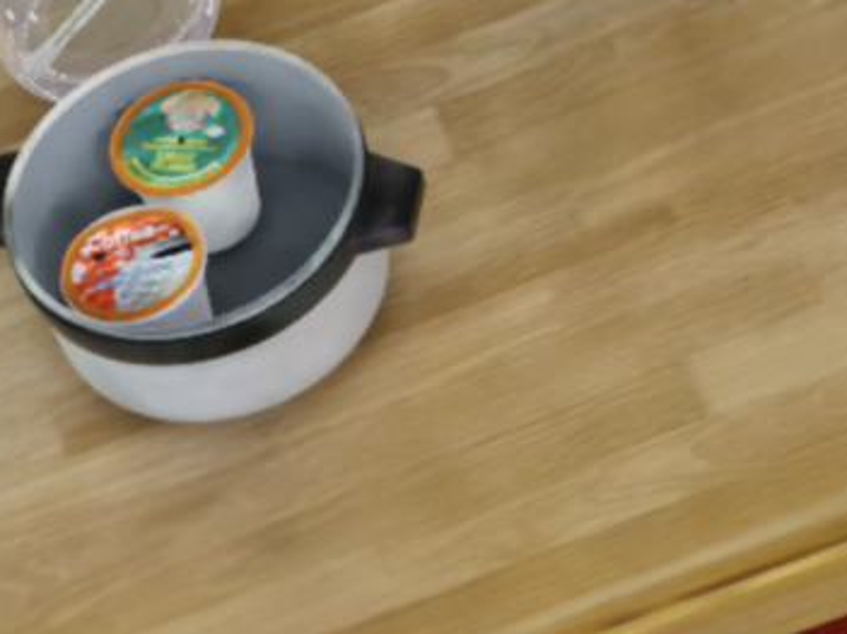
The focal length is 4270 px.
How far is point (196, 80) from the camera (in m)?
1.479
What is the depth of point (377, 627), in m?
1.388
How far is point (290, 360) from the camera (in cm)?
142.8
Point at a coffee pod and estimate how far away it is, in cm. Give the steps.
Location: (170, 150)
Edge pixels: (141, 99), (257, 215)
Size in the image = √((257 - 141)² + (215 - 99)²) = 164 px
Actual size ≈ 5.7 cm
Depth = focal length × actual size / size in the image = 4270 × 5.7 / 164 = 148.4 cm
